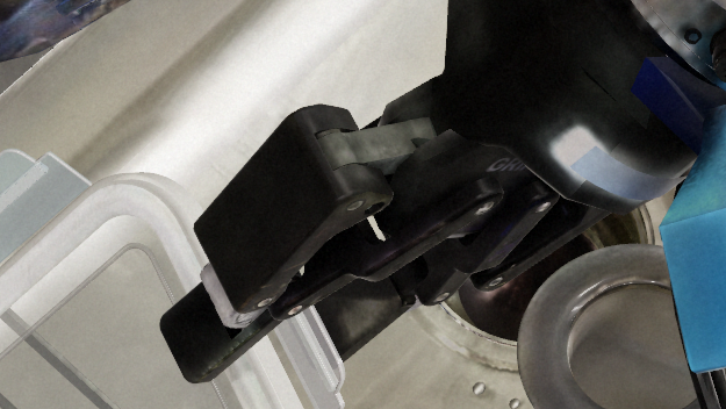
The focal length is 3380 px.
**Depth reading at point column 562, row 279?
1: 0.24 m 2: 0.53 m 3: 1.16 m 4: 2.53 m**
3: 1.16 m

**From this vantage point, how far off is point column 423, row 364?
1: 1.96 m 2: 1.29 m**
2: 1.29 m

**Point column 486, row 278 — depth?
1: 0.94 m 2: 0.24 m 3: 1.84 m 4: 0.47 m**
1: 0.94 m

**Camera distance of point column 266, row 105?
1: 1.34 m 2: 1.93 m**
1: 1.34 m

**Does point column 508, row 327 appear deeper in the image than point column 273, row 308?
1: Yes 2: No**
1: Yes

